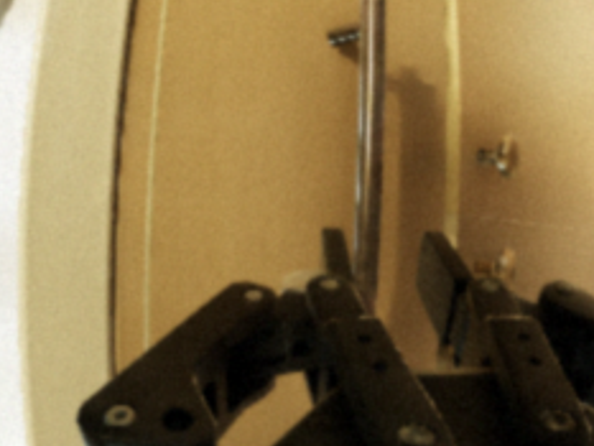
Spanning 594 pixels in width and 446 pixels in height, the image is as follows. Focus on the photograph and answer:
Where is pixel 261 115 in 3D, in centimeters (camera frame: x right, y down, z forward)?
(-1.5, -4.5, 21.4)

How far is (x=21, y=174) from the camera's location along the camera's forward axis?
149mm

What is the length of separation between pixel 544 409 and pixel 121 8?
17.4 cm

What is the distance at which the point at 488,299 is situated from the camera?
4.70 inches

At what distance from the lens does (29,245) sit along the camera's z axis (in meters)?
0.150

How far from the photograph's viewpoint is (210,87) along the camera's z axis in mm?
196

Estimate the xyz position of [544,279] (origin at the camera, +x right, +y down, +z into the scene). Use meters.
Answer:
(0.226, 0.050, 0.435)

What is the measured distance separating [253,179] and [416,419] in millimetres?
150

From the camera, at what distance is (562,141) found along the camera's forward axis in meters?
0.467

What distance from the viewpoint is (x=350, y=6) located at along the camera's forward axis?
25.1cm

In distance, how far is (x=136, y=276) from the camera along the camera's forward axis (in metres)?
0.177

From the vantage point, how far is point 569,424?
0.071m

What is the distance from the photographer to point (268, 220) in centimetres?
21.8

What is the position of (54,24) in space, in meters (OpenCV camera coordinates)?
(-0.080, -0.067, 0.151)

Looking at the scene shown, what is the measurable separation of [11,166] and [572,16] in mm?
594

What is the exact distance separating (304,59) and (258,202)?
71 millimetres

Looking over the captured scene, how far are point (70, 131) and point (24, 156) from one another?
1.8cm
